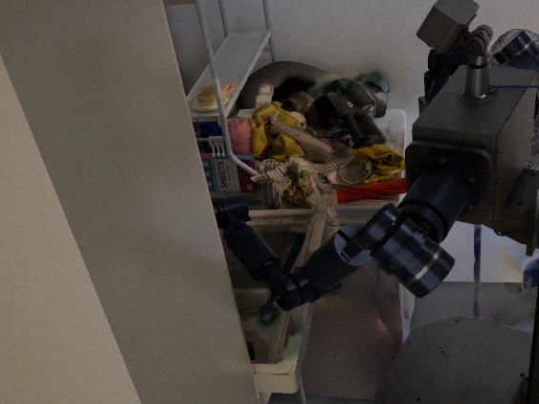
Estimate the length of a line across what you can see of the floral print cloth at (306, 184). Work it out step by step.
True size ≈ 12.6 cm
Endpoints: (305, 205), (308, 161)
Size in pixels = sqrt((308 - 305)^2 + (205 - 161)^2) = 44 px
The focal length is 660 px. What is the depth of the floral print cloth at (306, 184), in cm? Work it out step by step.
Distance from the camera = focal length * true size / size in pixels = 660 * 12.6 / 44 = 189.0 cm
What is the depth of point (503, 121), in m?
1.251
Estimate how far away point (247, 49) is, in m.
2.153
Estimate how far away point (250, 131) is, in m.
1.883
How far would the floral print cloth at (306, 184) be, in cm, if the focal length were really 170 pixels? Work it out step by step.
Distance from the camera = focal length * true size / size in pixels = 170 * 12.6 / 44 = 48.7 cm
